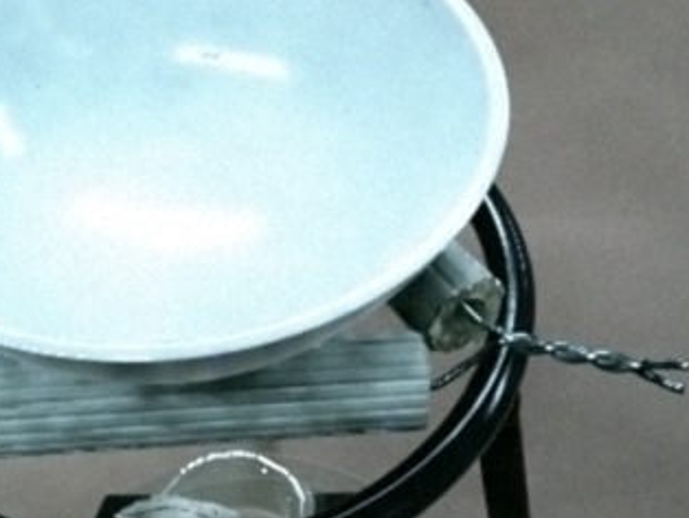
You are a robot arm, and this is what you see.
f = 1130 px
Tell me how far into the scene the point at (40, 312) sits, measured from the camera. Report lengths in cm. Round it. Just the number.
11

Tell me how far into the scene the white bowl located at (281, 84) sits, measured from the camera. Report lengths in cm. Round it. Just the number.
13

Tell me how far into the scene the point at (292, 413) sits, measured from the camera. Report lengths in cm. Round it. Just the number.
11

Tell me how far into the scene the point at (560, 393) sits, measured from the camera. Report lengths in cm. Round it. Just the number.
28

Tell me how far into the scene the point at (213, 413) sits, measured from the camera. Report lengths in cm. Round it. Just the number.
11

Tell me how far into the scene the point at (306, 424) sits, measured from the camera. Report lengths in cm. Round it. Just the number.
11

